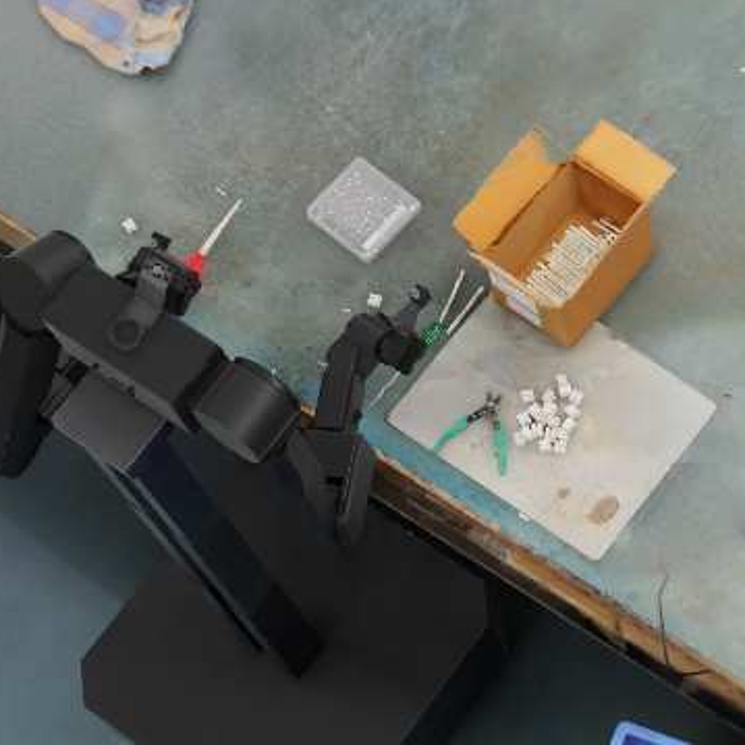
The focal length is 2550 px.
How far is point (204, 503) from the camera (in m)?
3.999
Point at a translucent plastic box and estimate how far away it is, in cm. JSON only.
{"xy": [364, 214], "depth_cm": 438.6}
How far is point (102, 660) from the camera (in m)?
4.732
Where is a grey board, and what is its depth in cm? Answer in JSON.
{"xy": [621, 443], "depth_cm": 414.9}
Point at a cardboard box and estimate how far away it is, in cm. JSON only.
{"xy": [588, 183], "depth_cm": 424.7}
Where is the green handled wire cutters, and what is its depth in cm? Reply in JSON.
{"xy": [503, 453], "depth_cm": 416.7}
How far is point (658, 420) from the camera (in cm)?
415.5
